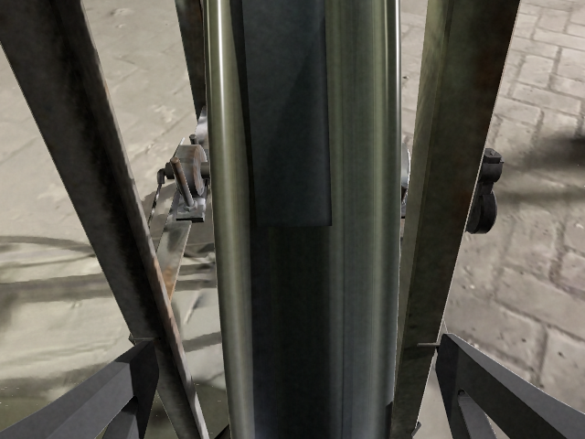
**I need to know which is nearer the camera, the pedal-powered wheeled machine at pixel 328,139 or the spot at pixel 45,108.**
pedal-powered wheeled machine at pixel 328,139

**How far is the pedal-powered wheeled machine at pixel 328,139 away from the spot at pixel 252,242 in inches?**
1

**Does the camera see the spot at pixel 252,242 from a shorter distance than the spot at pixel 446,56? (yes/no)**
yes

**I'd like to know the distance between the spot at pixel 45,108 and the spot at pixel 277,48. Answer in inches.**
5

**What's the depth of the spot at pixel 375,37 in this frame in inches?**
3

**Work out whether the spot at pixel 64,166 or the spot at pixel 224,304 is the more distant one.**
spot at pixel 64,166

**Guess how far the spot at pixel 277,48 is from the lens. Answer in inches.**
3

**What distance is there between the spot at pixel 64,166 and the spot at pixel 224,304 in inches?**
6

